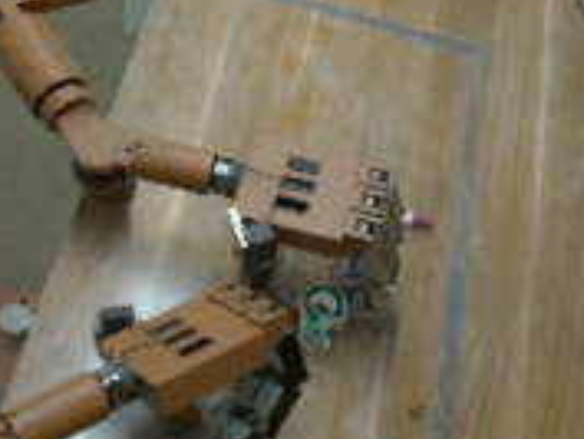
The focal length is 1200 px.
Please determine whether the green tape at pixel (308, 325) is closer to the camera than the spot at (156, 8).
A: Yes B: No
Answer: A
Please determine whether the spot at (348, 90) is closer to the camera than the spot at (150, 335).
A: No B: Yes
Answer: A
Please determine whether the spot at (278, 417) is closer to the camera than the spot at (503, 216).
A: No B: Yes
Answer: B
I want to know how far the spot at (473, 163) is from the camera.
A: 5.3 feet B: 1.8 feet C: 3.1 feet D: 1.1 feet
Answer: A
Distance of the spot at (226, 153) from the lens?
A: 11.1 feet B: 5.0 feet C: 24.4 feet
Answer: B
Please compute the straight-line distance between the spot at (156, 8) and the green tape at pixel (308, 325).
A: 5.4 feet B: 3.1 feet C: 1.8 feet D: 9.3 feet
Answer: C
